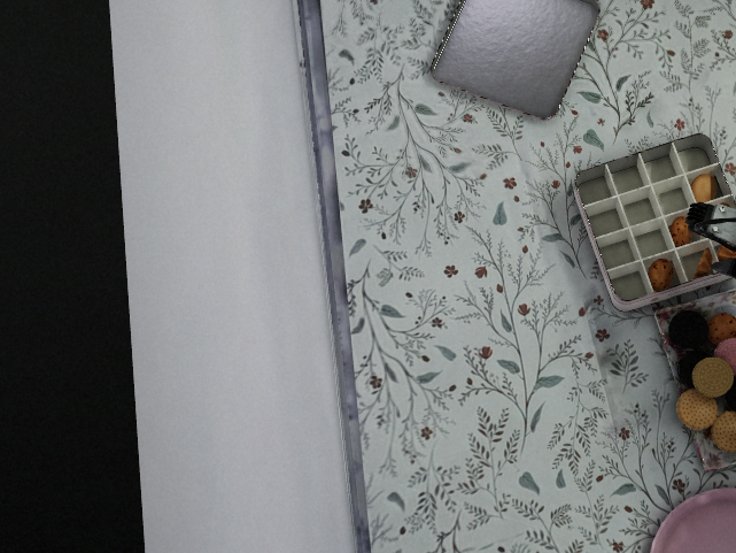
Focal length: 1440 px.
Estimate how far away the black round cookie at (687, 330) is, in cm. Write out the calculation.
True size ~ 5.1 cm
Opposite edges: (674, 344), (702, 316)
Size in pixels = sqrt((702 - 674)**2 + (344 - 316)**2) = 40 px
Depth = focal length * true size / size in pixels = 1440 * 5.1 / 40 = 183.6 cm
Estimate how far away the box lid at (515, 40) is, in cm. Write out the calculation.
True size ~ 18.6 cm
Opposite edges: (452, 17), (578, 64)
Size in pixels = sqrt((578 - 452)**2 + (64 - 17)**2) = 134 px
Depth = focal length * true size / size in pixels = 1440 * 18.6 / 134 = 199.9 cm
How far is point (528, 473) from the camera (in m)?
1.804
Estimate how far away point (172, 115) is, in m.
1.147
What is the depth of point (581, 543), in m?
1.773
